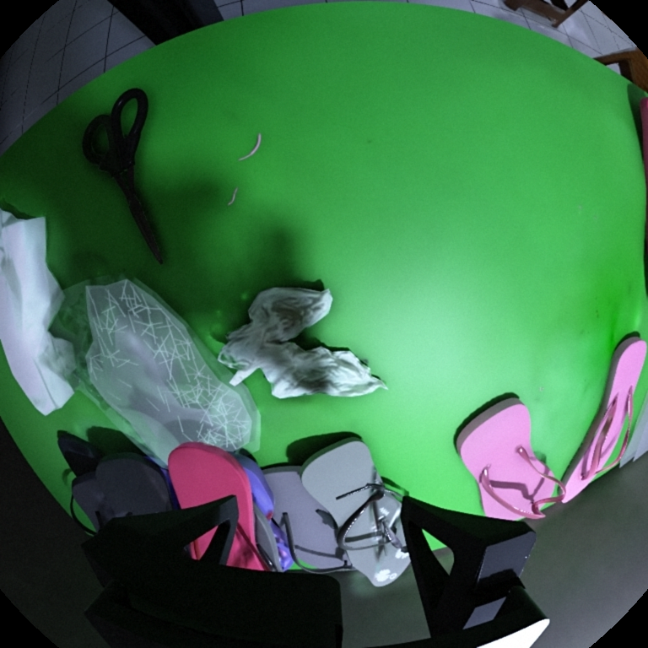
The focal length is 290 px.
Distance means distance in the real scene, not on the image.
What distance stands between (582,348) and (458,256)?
17.1cm

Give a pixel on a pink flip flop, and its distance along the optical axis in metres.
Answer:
[618,389], 0.197 metres

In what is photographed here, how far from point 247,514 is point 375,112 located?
285 millimetres

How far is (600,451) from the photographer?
0.20 meters

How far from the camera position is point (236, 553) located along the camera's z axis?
7.03 inches

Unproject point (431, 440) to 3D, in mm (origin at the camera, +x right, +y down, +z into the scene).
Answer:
(89, 97, 215)

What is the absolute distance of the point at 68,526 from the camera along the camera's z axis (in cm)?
31.3

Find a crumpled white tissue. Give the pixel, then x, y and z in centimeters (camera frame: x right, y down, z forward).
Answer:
[335,374], at (0.7, 3.1, 17.7)

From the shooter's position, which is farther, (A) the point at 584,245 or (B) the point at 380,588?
(B) the point at 380,588

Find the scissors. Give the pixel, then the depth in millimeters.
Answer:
(117,148), 133 millimeters

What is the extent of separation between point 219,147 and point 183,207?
0.04 metres

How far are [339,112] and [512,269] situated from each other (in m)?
0.15

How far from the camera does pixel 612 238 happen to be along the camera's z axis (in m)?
0.16

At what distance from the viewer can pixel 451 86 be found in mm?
129

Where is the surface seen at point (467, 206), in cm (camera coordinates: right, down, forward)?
(9.1, -7.4, 15.6)

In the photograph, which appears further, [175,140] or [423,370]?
[423,370]

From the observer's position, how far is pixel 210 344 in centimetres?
18.4

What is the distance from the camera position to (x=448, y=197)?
0.15m

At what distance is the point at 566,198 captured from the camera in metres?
0.15
